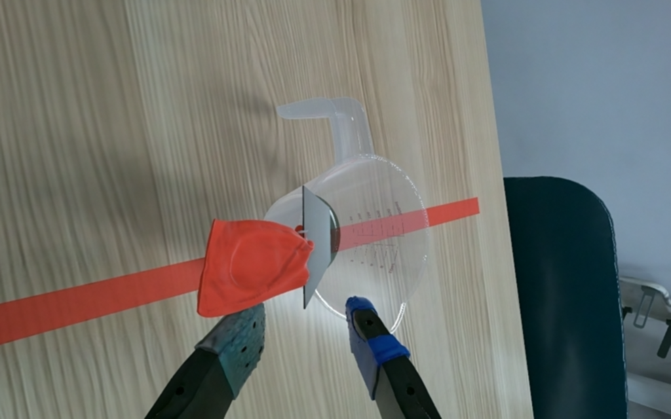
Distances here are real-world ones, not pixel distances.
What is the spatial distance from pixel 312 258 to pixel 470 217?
295 millimetres

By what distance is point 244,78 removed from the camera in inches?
9.22

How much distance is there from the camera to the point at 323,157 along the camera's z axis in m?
0.269

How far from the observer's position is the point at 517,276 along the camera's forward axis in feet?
1.614

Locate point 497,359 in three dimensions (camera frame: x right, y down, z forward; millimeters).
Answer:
(199, 186, 397)

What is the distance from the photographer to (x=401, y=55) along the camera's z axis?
0.326 metres

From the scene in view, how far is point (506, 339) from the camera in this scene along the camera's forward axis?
1.347 feet

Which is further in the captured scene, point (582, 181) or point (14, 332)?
point (582, 181)

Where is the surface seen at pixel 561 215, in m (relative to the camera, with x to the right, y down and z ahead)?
(0.309, 0.009, 0.440)

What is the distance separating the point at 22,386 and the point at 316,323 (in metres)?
0.172

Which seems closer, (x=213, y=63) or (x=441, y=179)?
(x=213, y=63)

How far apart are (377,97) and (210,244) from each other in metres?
0.276

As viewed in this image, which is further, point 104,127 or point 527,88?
point 527,88

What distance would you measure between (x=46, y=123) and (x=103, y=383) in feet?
0.481

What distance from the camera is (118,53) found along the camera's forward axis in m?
0.192

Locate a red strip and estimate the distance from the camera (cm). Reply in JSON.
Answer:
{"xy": [257, 267], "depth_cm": 7.8}

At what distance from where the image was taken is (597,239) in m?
0.433

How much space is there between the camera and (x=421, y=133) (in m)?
0.337
